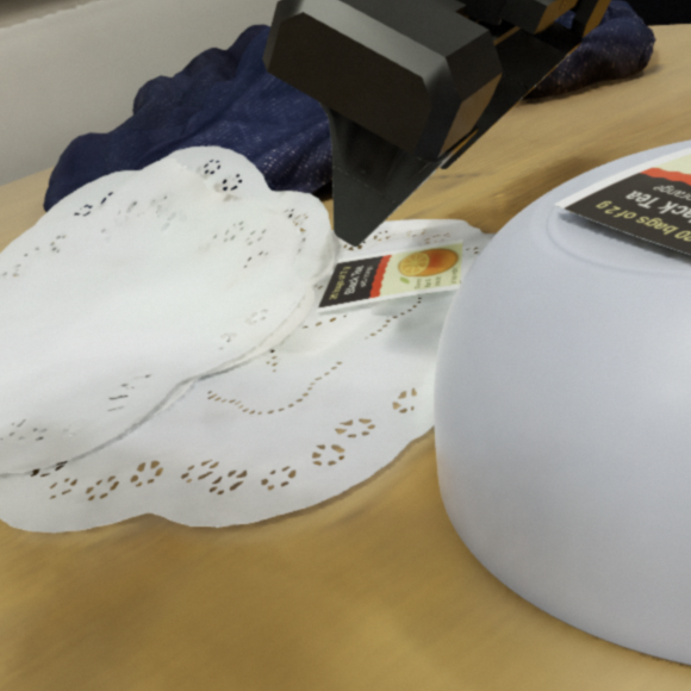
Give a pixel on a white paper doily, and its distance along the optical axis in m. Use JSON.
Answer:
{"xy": [20, 496], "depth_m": 0.303}

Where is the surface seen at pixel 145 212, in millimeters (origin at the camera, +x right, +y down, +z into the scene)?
(-112, -75, 494)

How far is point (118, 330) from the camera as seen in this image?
411 millimetres

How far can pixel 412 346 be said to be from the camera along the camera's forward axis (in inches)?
12.94

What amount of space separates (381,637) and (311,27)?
0.16m

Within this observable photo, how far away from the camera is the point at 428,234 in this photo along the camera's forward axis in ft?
1.41

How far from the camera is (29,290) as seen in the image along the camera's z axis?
0.49 m

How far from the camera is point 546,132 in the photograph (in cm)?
53.9

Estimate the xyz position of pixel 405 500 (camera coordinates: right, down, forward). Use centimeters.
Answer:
(1.7, 4.4, 25.0)

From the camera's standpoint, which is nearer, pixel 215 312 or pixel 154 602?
pixel 154 602

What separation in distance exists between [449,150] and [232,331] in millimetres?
148

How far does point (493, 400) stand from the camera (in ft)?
0.66

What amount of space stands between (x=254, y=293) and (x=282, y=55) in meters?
0.17

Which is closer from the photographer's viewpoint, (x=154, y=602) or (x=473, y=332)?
(x=473, y=332)

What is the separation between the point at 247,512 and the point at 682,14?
0.98 m

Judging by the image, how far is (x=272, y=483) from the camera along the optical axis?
0.27 meters

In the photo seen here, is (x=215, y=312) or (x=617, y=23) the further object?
(x=617, y=23)

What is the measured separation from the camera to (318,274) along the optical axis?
41.5 centimetres
